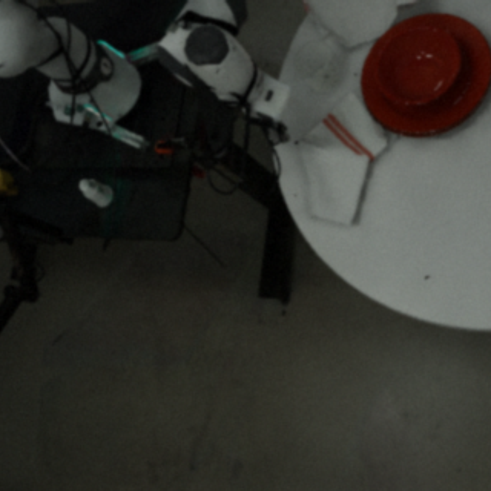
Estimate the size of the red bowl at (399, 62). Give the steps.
Physical size: about 16.3 cm
Opposite edges: (375, 65), (460, 65)
Size in the image = 460 - 375 = 85 px
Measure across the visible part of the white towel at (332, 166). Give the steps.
Physical size: about 23.9 cm
Opposite edges: (309, 210), (365, 104)
Size in the image = sqrt((365 - 309)^2 + (210 - 104)^2) = 120 px
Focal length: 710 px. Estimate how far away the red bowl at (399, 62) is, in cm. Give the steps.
Depth = focal length * physical size / size in the image = 710 * 16.3 / 85 = 136.2 cm
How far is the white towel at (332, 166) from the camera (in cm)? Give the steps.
Depth = focal length * physical size / size in the image = 710 * 23.9 / 120 = 141.4 cm
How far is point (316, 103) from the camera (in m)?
1.483
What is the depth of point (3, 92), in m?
1.758
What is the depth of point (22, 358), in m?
2.492
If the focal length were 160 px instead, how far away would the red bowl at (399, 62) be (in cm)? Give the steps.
Depth = focal length * physical size / size in the image = 160 * 16.3 / 85 = 30.7 cm
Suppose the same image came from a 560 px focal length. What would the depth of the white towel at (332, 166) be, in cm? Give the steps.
Depth = focal length * physical size / size in the image = 560 * 23.9 / 120 = 111.5 cm
